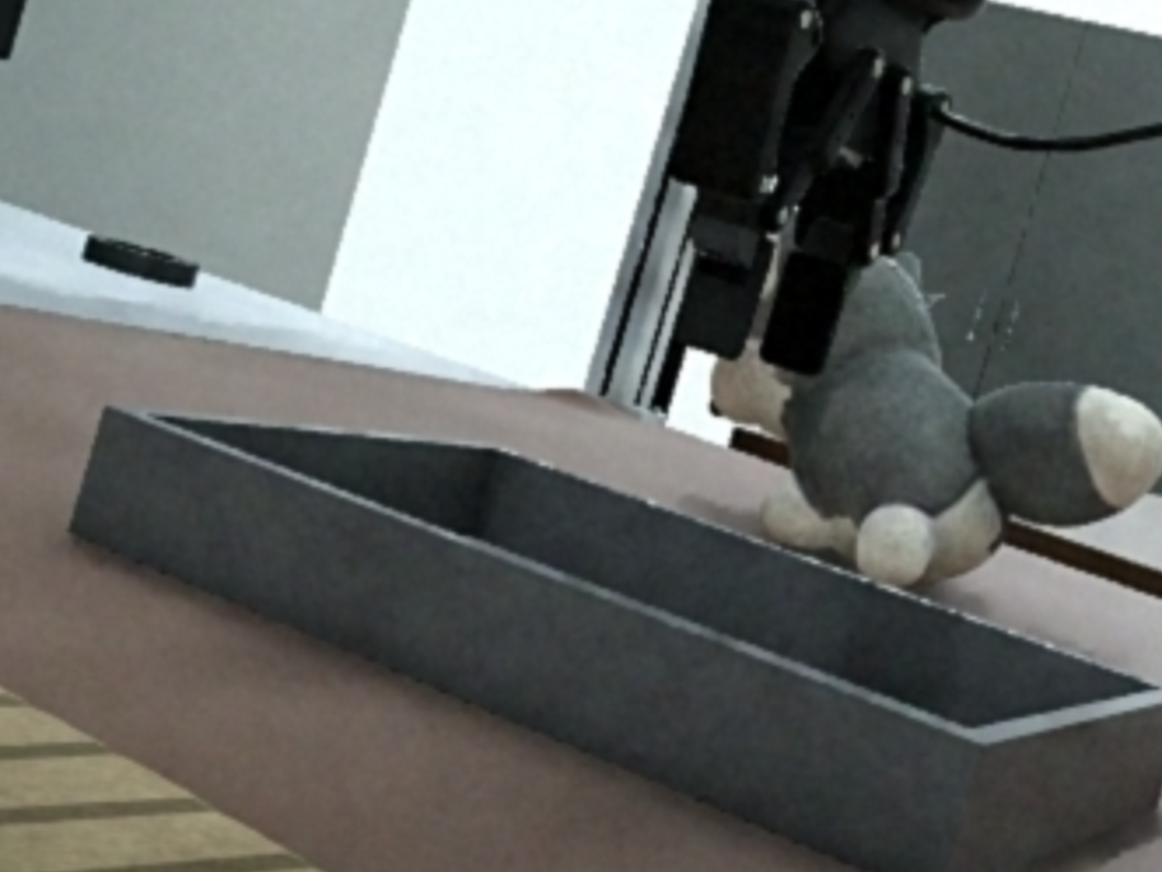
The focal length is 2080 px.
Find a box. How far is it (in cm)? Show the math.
Position in the image: (348, 520)
Edge pixels: (91, 447), (1126, 820)
Apparent span = √((1126 − 91)² + (820 − 447)²) = 1100 px
Actual span ≈ 31.9 cm
Depth = focal length × actual span / apparent span = 2080 × 31.9 / 1100 = 60.3 cm
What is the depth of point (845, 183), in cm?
66.4
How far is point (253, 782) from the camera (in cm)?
43.0
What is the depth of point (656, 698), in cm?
52.5
